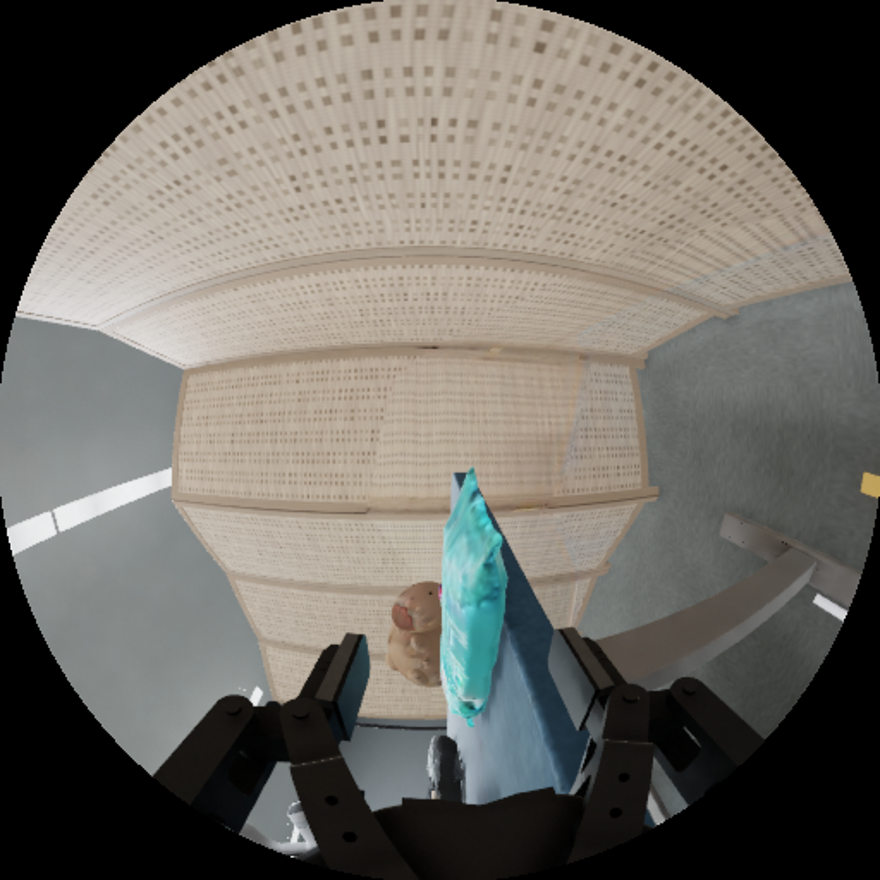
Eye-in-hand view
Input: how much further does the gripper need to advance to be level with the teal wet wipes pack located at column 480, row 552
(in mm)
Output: 53mm.
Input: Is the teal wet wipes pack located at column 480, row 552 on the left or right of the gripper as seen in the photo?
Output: Right.
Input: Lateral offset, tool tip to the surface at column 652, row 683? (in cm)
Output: 22.8cm right.
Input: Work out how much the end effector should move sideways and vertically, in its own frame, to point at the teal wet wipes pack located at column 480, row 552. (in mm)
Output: 13mm right, then 21mm up.
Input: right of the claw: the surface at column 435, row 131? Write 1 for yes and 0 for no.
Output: 0
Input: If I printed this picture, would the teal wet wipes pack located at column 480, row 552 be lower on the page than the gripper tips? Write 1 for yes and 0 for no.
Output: 0.
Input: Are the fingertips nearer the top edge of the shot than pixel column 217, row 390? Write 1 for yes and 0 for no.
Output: 0.
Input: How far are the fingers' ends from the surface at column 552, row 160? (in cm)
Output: 40.6cm.
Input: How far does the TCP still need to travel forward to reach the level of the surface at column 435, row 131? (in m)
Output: 0.095m.
